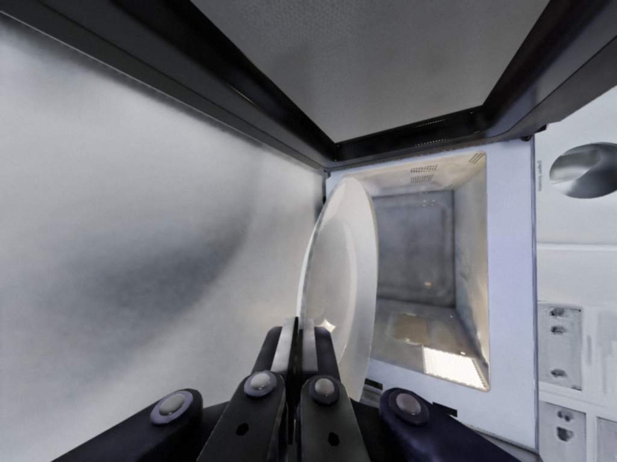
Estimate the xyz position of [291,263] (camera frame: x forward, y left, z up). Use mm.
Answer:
(247, 22, -43)

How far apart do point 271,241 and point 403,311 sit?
1.265 feet

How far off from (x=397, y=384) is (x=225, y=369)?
9.69 inches

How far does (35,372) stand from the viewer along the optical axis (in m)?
0.078

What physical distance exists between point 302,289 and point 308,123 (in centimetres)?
15.9

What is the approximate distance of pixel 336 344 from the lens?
0.521ft

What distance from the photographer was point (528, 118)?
0.517 feet

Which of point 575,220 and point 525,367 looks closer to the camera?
point 525,367

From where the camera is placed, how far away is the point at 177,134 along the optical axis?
12.7 centimetres

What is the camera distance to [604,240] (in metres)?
0.278

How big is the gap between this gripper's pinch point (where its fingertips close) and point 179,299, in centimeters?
9.1

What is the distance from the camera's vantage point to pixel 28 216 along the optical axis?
0.077m

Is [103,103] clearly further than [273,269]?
No

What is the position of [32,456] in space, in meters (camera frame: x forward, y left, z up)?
(0.077, 0.114, -0.093)

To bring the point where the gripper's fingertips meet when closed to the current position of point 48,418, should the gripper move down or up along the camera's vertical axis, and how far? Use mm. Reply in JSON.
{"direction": "down", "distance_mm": 30}

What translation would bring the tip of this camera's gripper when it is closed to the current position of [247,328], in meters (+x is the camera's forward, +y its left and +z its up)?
(0.088, 0.054, -0.043)

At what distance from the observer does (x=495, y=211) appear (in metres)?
0.212

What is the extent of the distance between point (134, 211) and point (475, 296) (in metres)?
0.432

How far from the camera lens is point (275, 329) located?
83 millimetres

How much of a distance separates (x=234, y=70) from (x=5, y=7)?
0.075m

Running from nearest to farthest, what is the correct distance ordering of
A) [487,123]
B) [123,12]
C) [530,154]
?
[123,12] → [487,123] → [530,154]

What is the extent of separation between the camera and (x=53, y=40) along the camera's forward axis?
83 mm

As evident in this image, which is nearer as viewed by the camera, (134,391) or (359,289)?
(134,391)

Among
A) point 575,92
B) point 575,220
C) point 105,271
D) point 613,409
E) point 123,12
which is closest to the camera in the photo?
point 123,12

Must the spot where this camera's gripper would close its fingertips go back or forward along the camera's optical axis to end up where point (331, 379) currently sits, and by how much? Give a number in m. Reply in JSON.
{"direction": "back", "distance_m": 0.043}

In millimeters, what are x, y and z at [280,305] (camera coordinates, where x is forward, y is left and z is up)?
(224, 34, -90)

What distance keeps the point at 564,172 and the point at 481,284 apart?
225 millimetres
